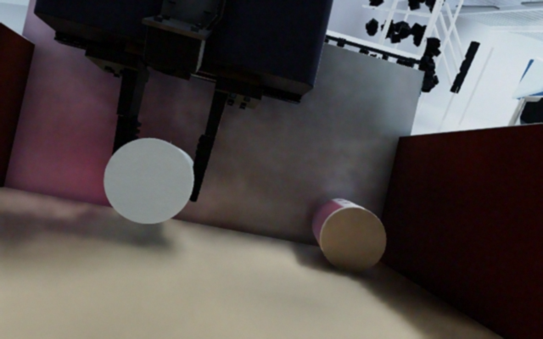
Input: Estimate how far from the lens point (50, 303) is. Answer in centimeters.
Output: 10.6 cm
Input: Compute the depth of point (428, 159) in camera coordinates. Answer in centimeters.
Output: 25.2 cm
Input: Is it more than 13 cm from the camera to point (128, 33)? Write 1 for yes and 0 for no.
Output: 1
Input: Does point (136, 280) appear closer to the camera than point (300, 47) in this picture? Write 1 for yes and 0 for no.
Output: 1
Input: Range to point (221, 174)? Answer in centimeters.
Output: 27.7 cm
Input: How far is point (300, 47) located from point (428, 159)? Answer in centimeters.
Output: 12.1 cm
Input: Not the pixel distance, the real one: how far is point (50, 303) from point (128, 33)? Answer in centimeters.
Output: 13.5 cm
